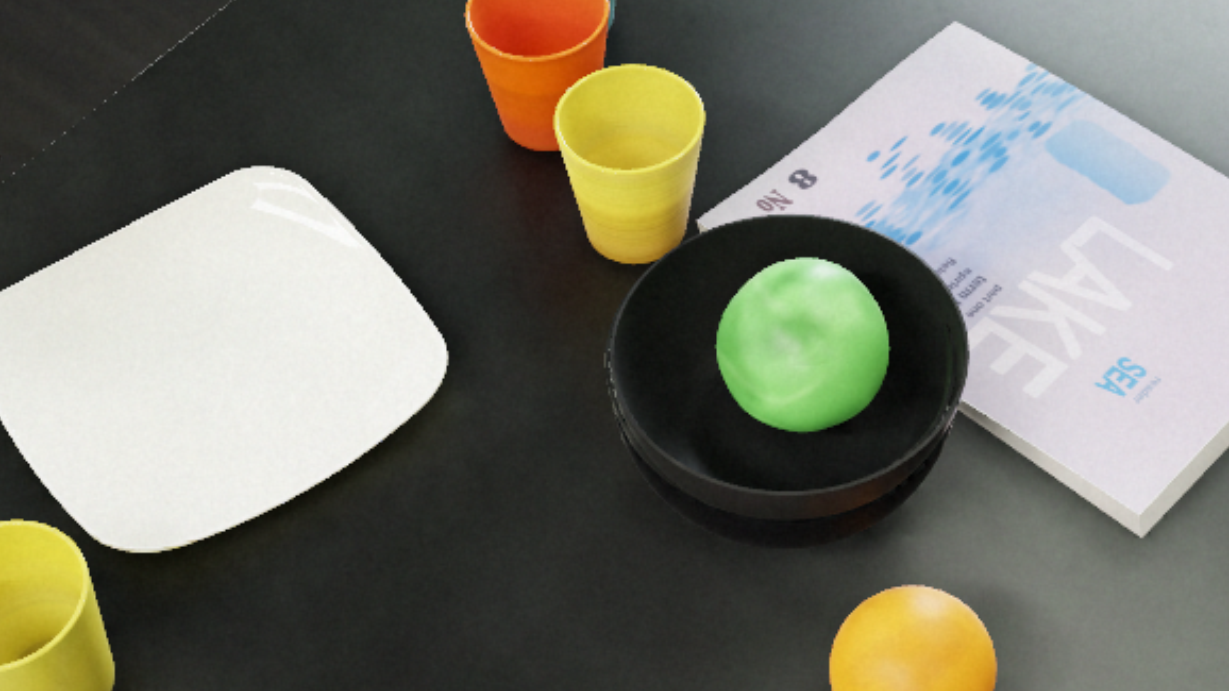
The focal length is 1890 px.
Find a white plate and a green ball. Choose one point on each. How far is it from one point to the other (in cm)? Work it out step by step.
White plate: pixel (211, 311), depth ≈ 101.2 cm
Green ball: pixel (798, 324), depth ≈ 85.0 cm
Offset across the image ≈ 30.6 cm
Depth offset = 101.2 − 85.0 = 16.2 cm
Total distance = √(offset across the image² + depth offset²) = √(30.6² + 16.2²) = 34.6 cm
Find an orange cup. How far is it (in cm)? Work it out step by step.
Location: (534, 41)
Opposite edges: (478, 56), (603, 56)
Apparent size = 603 − 478 = 125 px
Real size ≈ 6.8 cm
Distance = focal length × real size ÷ apparent size = 1890 × 6.8 ÷ 125 = 102.8 cm
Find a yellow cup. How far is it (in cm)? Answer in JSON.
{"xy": [26, 600], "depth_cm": 88.2}
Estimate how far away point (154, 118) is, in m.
1.097
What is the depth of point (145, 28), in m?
2.204
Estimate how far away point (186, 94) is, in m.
1.107
